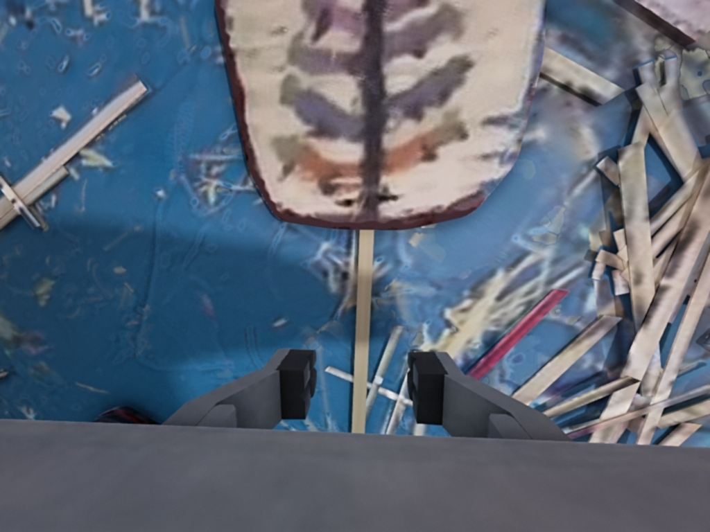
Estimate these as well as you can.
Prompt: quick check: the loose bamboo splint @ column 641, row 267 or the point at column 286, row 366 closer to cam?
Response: point at column 286, row 366

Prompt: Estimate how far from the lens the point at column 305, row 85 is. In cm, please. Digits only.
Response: 11.9

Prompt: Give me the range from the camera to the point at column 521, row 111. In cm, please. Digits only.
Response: 11.6

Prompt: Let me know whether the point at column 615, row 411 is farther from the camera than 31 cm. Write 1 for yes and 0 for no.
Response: 0

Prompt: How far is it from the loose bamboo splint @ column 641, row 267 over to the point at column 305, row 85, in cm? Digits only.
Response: 21.4

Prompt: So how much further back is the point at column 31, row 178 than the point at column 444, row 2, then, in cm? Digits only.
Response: 2.2

